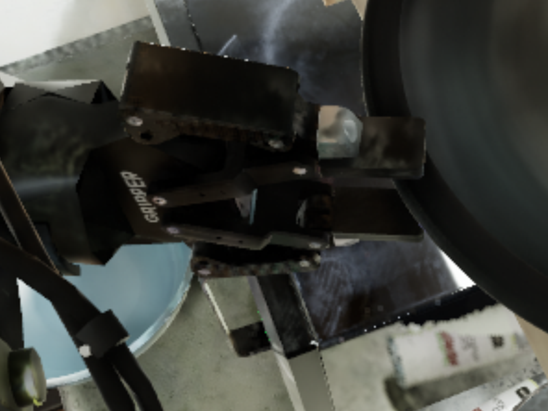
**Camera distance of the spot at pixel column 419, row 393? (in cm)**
93.8 centimetres.

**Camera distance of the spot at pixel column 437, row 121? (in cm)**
39.1 centimetres.

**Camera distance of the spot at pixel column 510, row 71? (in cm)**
40.0 centimetres.

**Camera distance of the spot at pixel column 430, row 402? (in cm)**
97.6 centimetres.

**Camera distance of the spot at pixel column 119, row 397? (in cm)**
22.5 centimetres.

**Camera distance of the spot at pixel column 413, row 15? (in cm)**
41.7 centimetres.

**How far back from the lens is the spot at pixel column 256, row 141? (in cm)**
34.6 centimetres.

